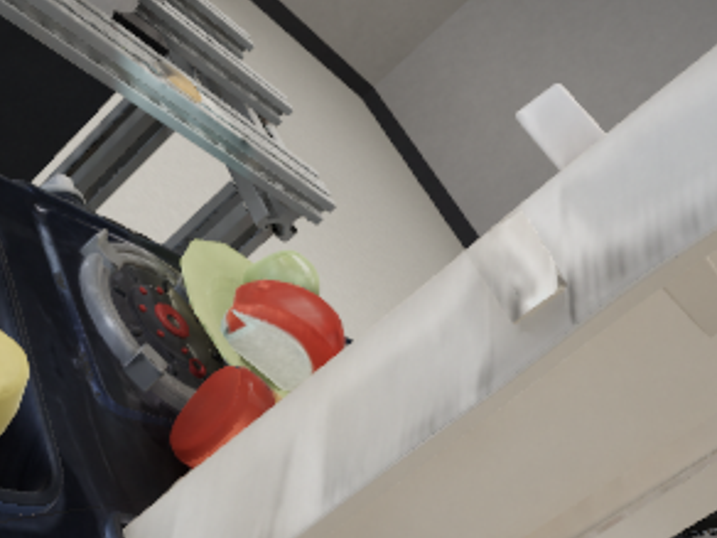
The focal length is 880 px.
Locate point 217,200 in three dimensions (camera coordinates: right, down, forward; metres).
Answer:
(-0.108, -0.052, 0.667)

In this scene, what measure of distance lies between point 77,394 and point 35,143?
371mm

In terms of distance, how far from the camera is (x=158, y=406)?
291 mm

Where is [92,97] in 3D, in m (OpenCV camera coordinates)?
(-0.178, -0.114, 0.580)

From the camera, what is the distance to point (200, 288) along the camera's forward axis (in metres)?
0.35

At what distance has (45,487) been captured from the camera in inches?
8.64

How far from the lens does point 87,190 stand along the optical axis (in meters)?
0.80

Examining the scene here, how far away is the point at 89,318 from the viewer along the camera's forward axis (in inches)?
11.55

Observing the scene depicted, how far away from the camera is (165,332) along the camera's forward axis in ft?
1.05

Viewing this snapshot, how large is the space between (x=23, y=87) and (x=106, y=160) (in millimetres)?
218

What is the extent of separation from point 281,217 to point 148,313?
13.00 inches

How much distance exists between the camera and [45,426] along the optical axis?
0.23 m

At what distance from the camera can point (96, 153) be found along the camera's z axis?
0.77 metres

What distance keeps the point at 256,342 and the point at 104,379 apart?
7.8 centimetres

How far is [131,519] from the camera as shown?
239 millimetres

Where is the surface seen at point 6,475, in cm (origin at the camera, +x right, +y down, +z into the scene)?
(-9.8, 5.7, 23.5)
